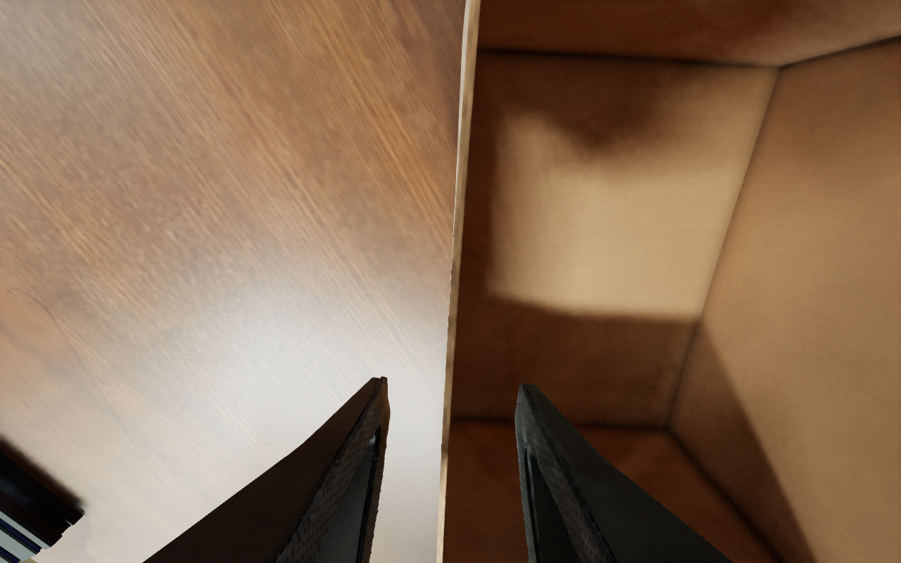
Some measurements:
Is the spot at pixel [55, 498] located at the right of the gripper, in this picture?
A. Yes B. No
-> B
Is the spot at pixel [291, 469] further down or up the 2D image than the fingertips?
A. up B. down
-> B
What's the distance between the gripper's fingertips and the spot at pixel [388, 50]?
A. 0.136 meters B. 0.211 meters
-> A
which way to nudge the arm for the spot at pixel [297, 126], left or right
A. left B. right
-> A
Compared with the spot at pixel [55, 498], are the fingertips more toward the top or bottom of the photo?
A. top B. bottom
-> A
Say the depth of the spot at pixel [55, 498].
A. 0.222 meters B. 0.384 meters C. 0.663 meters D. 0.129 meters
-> A
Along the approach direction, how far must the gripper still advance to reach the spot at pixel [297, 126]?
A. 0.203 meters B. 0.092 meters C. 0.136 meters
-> B
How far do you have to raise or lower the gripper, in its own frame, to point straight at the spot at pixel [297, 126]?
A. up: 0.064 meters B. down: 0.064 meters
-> A
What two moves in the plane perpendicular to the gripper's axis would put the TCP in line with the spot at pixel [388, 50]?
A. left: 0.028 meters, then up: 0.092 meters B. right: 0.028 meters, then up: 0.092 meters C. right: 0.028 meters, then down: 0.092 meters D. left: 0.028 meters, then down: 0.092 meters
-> A
